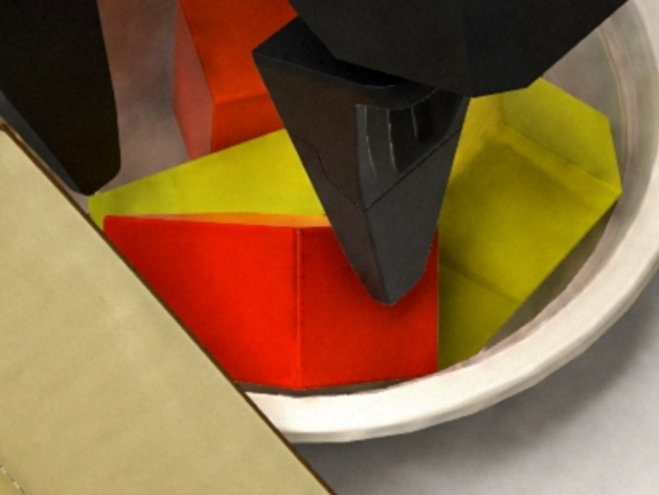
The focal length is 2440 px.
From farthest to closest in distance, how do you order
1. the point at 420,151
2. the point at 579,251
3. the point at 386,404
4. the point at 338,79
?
the point at 579,251 > the point at 386,404 > the point at 420,151 > the point at 338,79

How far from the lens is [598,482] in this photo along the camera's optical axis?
50.3 centimetres

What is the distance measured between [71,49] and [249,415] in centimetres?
8.7

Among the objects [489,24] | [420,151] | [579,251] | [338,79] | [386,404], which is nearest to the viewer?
[489,24]

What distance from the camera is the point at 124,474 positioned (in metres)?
0.423

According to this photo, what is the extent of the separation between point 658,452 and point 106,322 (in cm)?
14.1

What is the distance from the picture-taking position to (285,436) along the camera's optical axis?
0.438 metres

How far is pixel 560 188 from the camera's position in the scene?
46.9cm

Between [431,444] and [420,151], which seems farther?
[431,444]

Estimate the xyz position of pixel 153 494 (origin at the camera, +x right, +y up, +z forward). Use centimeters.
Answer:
(-3.1, -4.3, 42.4)

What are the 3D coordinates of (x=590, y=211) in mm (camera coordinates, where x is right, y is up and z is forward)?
(50, 7, 471)

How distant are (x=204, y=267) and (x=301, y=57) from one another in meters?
0.087

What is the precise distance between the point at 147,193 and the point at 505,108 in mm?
85

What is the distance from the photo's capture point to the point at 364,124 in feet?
1.251

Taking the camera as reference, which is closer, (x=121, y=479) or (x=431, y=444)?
(x=121, y=479)

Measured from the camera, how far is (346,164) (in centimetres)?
39.3

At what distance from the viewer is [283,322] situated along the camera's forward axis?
0.438 meters

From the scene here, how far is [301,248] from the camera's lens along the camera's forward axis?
43.5cm

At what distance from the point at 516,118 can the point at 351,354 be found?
0.058 m

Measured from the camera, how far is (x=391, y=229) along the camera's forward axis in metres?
0.418

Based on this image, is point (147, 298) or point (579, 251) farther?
point (579, 251)

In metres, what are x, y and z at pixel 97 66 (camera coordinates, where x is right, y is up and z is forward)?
(-0.045, 0.035, 0.473)

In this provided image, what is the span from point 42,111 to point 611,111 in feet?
0.380
